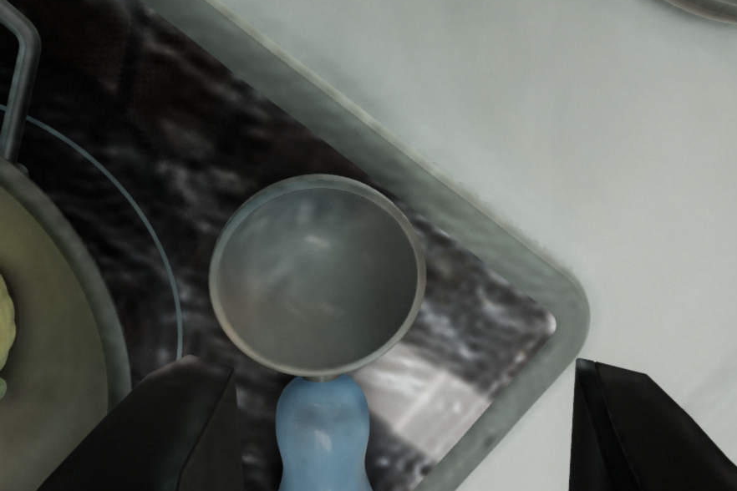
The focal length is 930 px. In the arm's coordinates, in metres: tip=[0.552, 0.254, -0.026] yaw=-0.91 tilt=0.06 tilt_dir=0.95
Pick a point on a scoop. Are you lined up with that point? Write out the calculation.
Scoop: pixel (302, 244)
Going straight down, the gripper lands at: (413, 307)
Error right in the image ≈ -0.020 m
Error up in the image ≈ 0.015 m
Image right, in the arm's axes = (cos(yaw), sin(yaw)) = (cos(-0.91), sin(-0.91)) = (0.614, -0.790)
Image up, in the arm's axes = (-sin(yaw), cos(yaw)) = (0.790, 0.614)
Move = error right × image right + error up × image up = -0.020 × (0.614, -0.790) + 0.015 × (0.790, 0.614) = (0.000, 0.025) m
Target = tip + move = (0.552, 0.254) + (0.000, 0.025) = (0.552, 0.279) m
Distance to move = √(0.000² + 0.025²) = 0.025 m
Lined up (within 0.02 m)? 0.025 ≥ 0.02, so no
